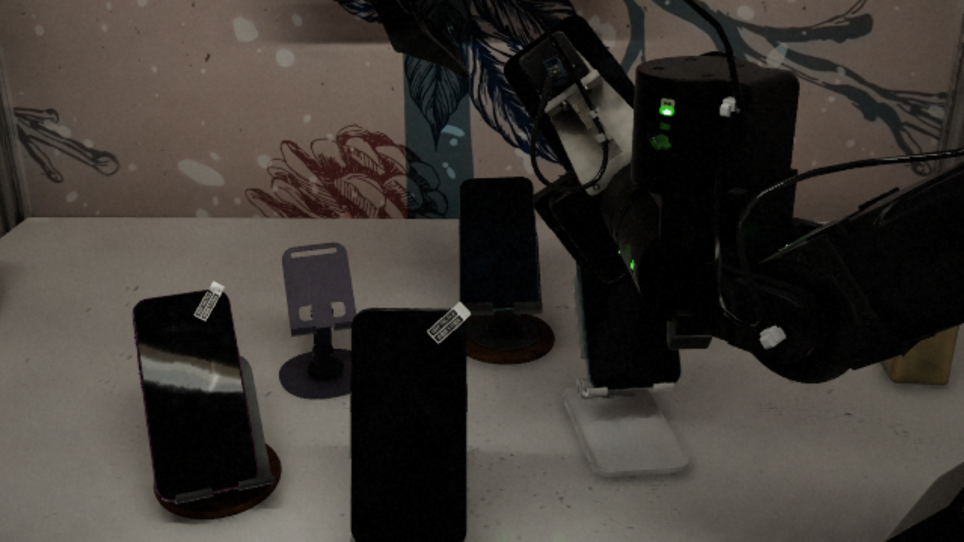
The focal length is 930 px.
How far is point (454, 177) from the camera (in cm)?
120.4
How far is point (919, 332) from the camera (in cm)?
37.7
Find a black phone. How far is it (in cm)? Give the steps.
Pixel: (420, 403)
Edges: (351, 421), (467, 421)
Size in pixels = 467 - 351 = 116 px
Physical size: about 7.1 cm
Depth = focal length * physical size / size in pixels = 930 * 7.1 / 116 = 56.9 cm
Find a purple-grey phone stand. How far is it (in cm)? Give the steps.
Pixel: (305, 278)
Edges: (316, 399), (320, 243)
Size in pixels = sqrt((320 - 316)^2 + (399 - 243)^2) = 156 px
Physical size: about 13.7 cm
Depth = focal length * physical size / size in pixels = 930 * 13.7 / 156 = 81.7 cm
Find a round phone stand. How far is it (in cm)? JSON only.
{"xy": [525, 338], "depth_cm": 86.5}
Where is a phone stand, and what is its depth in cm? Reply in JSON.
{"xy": [202, 506], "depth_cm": 66.4}
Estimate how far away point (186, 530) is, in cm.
65.2
